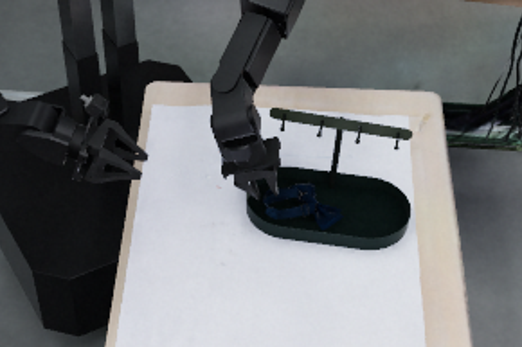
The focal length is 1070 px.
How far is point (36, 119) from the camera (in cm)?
165.6
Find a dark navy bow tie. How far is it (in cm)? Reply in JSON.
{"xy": [326, 222], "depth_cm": 189.3}
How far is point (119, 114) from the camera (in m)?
2.46
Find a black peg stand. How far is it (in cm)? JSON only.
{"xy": [378, 220], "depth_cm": 191.5}
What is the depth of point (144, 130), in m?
2.09
